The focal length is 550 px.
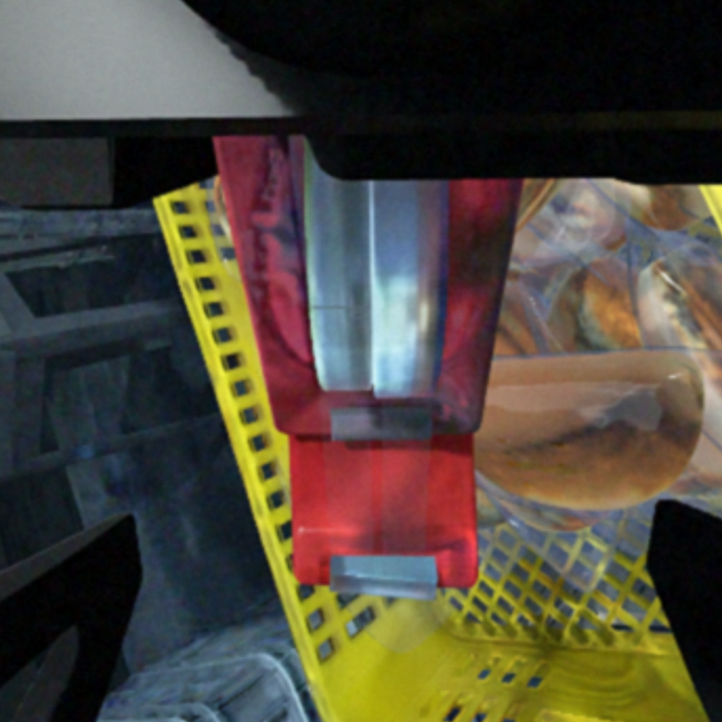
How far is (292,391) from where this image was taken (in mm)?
171

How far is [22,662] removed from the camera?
70 millimetres

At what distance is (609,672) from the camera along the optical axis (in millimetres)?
429

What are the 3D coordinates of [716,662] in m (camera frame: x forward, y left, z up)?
(0.082, -0.050, -0.041)

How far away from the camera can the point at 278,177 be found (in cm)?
11.3

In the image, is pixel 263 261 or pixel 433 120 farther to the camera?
pixel 263 261

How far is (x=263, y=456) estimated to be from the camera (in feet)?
1.631

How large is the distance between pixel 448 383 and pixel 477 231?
0.186ft

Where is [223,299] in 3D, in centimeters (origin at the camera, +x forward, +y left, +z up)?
(51.0, 12.8, 6.0)

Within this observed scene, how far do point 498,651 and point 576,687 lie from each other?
0.301 ft

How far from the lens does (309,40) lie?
0.047 metres

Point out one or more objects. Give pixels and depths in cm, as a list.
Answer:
- light grey crate (227, 710): 76.0 cm

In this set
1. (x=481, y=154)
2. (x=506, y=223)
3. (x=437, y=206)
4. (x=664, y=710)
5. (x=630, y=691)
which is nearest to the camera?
(x=481, y=154)

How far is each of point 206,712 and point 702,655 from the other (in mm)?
808

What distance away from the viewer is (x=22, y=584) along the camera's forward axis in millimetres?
70

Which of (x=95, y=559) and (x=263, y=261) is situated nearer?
(x=95, y=559)

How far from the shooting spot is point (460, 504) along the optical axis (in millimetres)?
172

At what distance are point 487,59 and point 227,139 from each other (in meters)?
0.072
